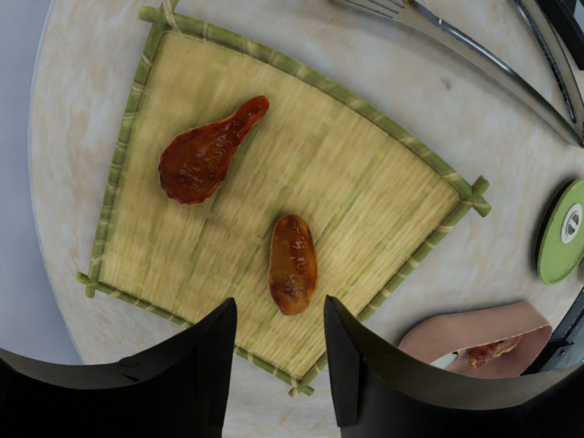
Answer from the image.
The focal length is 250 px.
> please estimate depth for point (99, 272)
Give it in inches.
6 inches
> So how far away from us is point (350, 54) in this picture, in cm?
12 centimeters
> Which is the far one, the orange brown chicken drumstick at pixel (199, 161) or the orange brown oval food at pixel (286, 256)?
the orange brown oval food
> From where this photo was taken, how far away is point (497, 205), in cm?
15 centimeters
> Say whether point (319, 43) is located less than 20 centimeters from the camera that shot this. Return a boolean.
true
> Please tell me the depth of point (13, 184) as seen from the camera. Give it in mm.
155 millimeters
